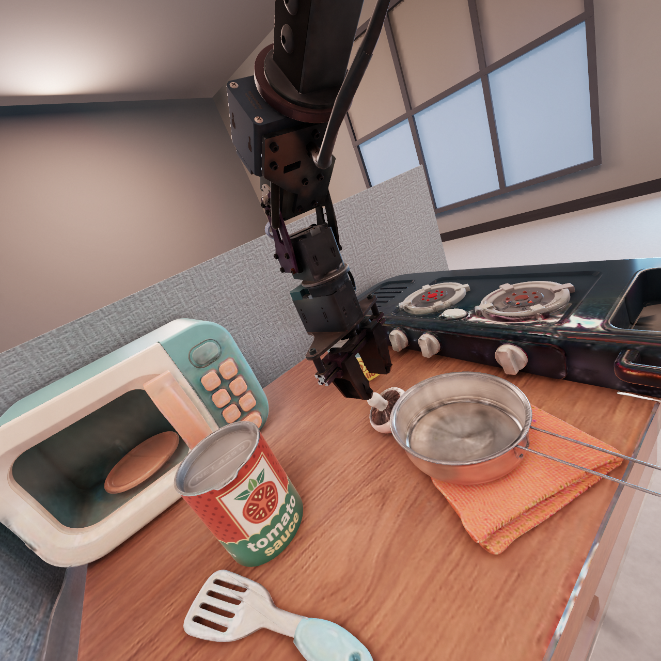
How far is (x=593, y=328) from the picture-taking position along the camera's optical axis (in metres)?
0.24

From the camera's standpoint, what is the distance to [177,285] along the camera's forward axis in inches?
15.75

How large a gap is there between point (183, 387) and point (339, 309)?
188 mm

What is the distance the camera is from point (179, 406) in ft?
0.97

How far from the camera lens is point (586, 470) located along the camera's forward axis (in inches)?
6.47

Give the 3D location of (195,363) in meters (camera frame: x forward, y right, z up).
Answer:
(0.318, -0.139, -0.034)

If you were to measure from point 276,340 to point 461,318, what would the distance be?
275 mm

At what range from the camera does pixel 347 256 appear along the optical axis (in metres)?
0.55

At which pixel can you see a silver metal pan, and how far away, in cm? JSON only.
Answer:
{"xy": [439, 411], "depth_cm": 27.6}

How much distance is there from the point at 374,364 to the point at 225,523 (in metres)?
0.17

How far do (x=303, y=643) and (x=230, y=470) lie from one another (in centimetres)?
10.2

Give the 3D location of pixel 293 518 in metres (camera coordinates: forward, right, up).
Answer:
(0.235, -0.028, -0.143)

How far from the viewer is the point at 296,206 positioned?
20.7 cm

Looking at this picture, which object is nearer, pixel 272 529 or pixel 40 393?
pixel 272 529

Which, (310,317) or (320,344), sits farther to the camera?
(310,317)

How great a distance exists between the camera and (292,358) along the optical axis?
0.51 meters

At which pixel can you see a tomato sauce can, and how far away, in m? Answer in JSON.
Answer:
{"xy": [244, 516], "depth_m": 0.208}

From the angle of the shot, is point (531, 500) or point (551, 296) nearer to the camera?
point (531, 500)

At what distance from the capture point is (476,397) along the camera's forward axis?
26.9 centimetres
